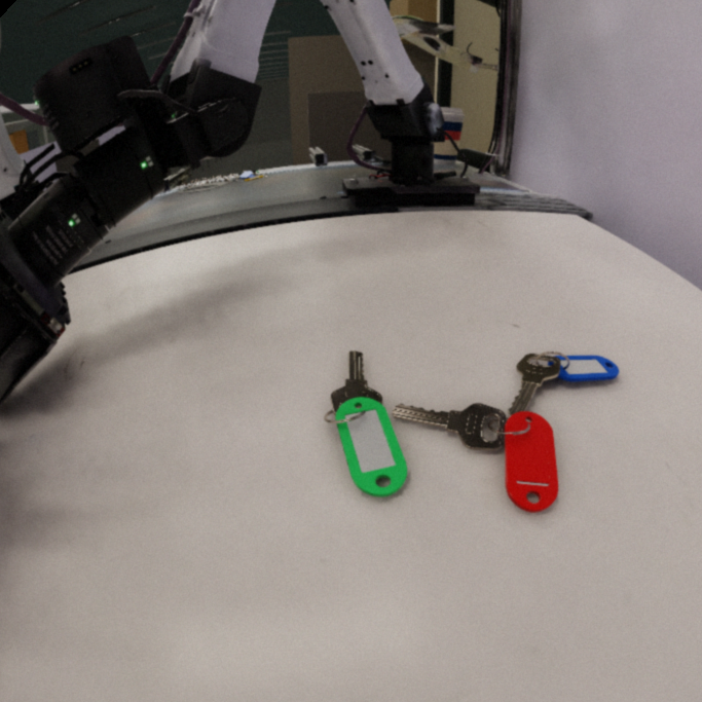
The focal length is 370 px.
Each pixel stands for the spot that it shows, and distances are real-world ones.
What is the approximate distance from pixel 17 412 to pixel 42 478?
84 mm

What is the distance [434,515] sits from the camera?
4.84 inches

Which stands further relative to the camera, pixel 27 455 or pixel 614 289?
pixel 614 289

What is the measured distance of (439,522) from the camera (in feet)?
0.394

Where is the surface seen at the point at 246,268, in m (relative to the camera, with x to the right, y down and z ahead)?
(-0.095, -0.074, 0.316)

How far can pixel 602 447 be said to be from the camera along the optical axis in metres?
0.136

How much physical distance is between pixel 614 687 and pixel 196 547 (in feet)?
0.511

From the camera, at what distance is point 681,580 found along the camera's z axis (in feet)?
0.253

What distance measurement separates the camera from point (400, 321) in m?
0.230

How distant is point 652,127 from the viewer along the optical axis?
33.0 cm

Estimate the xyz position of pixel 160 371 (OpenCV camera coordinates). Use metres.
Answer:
(-0.117, 0.011, 0.204)

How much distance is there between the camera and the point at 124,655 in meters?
0.079

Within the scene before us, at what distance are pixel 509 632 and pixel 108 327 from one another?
0.322 m

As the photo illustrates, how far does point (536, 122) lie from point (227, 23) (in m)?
0.675

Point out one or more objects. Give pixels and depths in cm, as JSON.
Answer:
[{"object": "red tag", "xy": [538, 474], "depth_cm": 12.6}, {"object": "green tag", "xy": [366, 433], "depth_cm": 15.1}, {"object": "key", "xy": [473, 415], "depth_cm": 15.5}]

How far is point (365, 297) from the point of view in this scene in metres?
0.257

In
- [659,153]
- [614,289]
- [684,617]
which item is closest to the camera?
[684,617]
